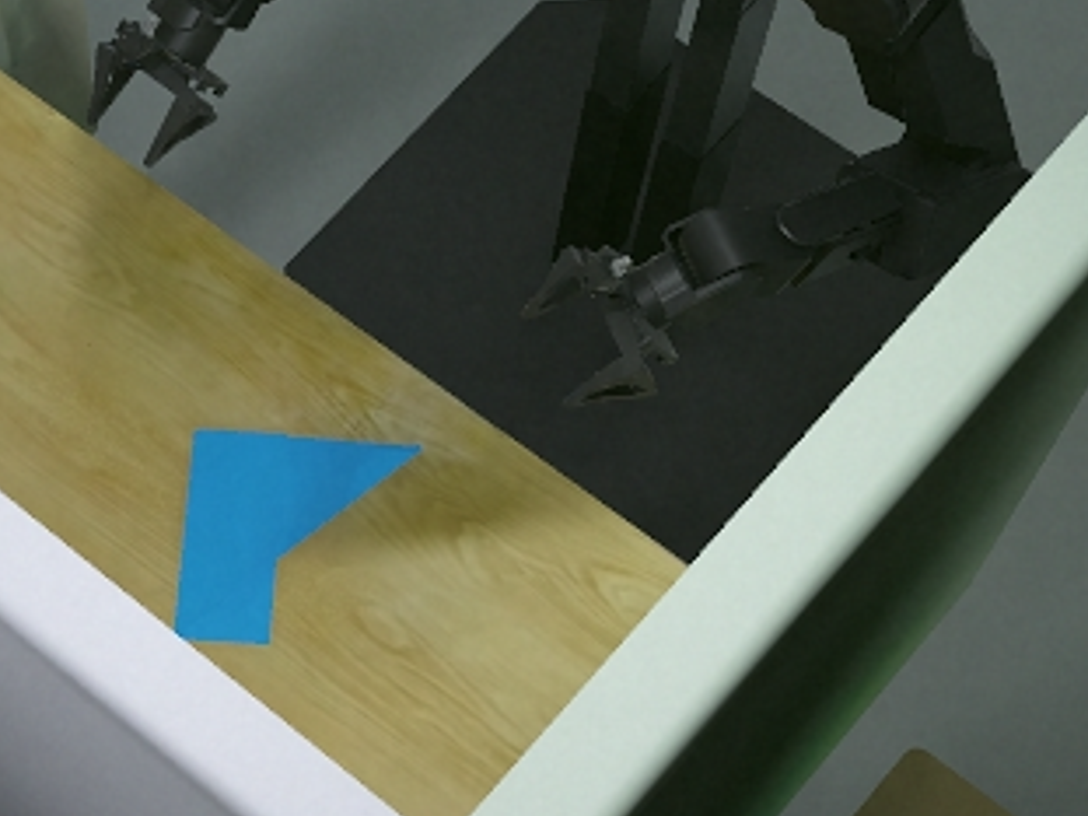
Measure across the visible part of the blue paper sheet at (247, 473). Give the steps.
Physical span: about 13.2 cm
Opposite edges: (215, 431), (300, 542)
Span in pixels = sqrt((300 - 215)^2 + (542 - 431)^2) = 140 px
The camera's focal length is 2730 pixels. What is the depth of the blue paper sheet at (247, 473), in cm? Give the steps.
Distance = focal length * physical span / span in pixels = 2730 * 13.2 / 140 = 257.4 cm
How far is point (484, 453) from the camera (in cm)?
247.3
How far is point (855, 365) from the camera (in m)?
3.063
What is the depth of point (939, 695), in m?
3.150
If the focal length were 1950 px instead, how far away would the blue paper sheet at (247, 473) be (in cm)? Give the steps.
Distance = focal length * physical span / span in pixels = 1950 * 13.2 / 140 = 183.9 cm
